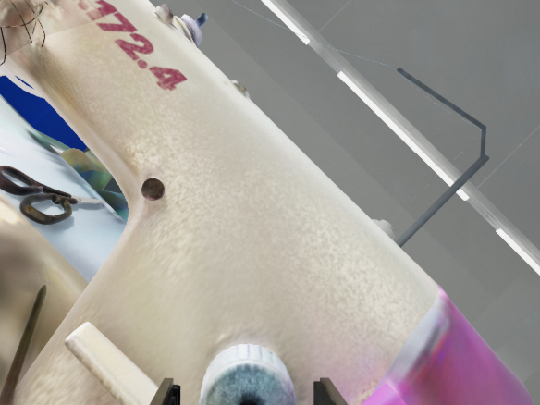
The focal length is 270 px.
Operator: For the hand to aim right at the cream rectangular lever at [110, 363], up or down according to its camera?
Robot: Up.
Operator: For the hand to aim right at the black handled scissors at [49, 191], up or down according to its camera?
Robot: Up.
Operator: For the hand to aim right at the point at [154, 185], up or down according to its camera?
Robot: Up.
Operator: Looking down from my wrist, is the cream rectangular lever at [110, 363] off to my left? Return a boolean.
Robot: True
